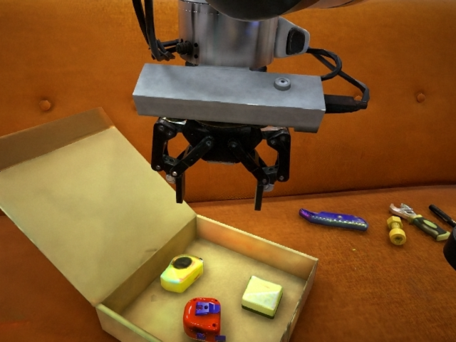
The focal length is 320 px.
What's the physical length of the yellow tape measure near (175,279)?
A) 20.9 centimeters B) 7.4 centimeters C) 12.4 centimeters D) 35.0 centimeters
B
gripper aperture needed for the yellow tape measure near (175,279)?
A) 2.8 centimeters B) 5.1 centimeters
B
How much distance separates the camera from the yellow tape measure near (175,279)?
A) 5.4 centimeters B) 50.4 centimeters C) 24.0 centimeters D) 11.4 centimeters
B
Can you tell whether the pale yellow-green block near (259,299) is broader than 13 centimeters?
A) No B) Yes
A
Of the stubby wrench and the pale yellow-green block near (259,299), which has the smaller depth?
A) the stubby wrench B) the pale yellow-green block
B
